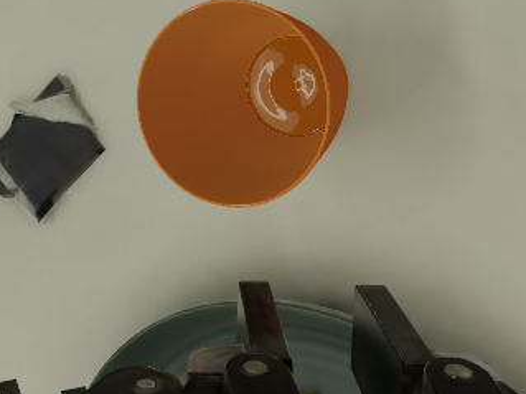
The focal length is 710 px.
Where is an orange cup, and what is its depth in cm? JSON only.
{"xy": [267, 107], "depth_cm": 33.8}
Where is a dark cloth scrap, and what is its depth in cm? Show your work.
Location: (23, 155)
Edge pixels: (12, 120), (76, 179)
Size in the image = √((76 - 12)² + (179 - 120)²) = 87 px
Actual size ≈ 5.2 cm
Distance from the camera = focal length × actual size / size in the image = 710 × 5.2 / 87 = 42.4 cm
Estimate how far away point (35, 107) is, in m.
0.399
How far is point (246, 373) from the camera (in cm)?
11.7
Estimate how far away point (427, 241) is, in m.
0.312
